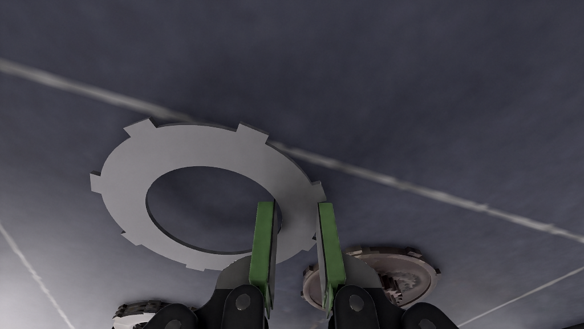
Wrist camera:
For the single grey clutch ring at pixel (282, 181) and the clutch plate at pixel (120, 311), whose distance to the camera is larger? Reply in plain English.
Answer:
Looks like the clutch plate.
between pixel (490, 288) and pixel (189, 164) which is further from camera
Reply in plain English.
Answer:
My answer is pixel (490, 288).
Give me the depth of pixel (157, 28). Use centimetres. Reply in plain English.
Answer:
Pixel (157, 28) sits about 8.0 cm away.
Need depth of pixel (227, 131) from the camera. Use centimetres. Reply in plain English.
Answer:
Estimated at 7.8 cm.
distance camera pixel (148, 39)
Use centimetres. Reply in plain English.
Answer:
The depth is 8.2 cm.
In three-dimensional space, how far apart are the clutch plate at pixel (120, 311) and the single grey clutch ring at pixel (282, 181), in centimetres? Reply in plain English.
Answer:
24.3 cm
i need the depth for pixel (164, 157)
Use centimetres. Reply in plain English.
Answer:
The camera is 8.5 cm from pixel (164, 157).
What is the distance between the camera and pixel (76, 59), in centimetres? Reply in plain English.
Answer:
Somewhere near 8.6 cm.
